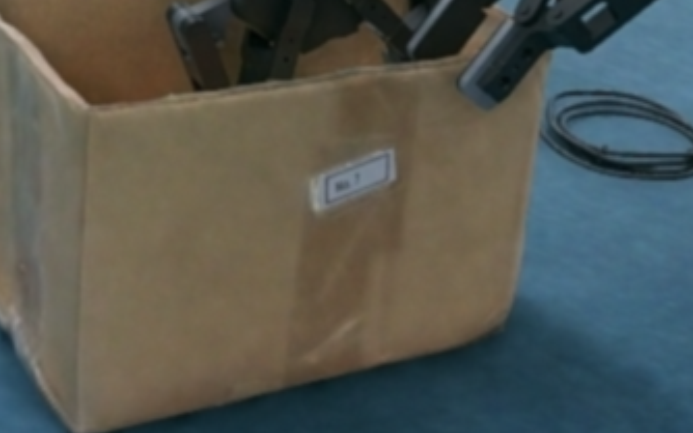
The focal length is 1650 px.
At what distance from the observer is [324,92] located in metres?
0.701

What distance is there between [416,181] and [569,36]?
104 millimetres

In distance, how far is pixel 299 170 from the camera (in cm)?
71.7

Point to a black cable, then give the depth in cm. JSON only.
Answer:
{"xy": [598, 154], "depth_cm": 102.9}

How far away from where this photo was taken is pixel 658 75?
1.189 meters

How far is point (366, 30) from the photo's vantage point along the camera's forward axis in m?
0.863

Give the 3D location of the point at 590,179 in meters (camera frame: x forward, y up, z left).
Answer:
(1.017, 0.023, -0.151)

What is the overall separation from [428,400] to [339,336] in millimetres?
52

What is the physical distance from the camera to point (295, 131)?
2.308 ft

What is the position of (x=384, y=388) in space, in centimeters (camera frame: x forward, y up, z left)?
(78.3, -8.2, -1.8)

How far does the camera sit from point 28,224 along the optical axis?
0.747 m

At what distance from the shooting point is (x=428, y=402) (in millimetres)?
775

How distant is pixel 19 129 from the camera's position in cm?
73.5

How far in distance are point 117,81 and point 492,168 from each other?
7.28 inches

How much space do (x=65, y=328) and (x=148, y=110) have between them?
109mm
